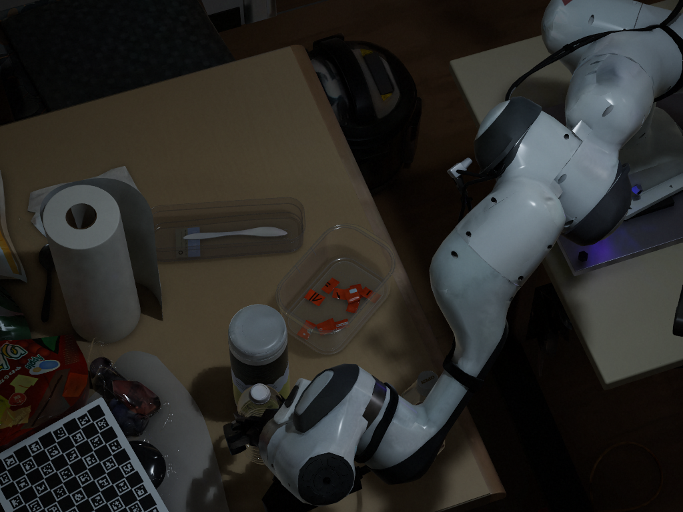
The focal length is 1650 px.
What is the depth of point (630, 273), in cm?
253.7
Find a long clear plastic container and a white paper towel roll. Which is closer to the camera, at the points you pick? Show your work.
Long clear plastic container: at (199, 215), depth ≈ 264.9 cm
White paper towel roll: at (123, 249), depth ≈ 238.3 cm
Depths: 238.3 < 264.9
Answer: white paper towel roll
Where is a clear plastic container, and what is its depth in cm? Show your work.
Pixel: (377, 263)
Opposite edges: (293, 336), (378, 236)
Size in the image = √((378 - 293)² + (336 - 236)²) = 131 px
Physical size ≈ 20.2 cm
Distance from the camera = focal length × physical size / size in the image = 1650 × 20.2 / 131 = 254.4 cm
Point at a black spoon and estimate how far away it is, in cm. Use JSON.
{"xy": [47, 263], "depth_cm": 262.0}
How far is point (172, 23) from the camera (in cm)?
324.1
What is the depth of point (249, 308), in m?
2.331
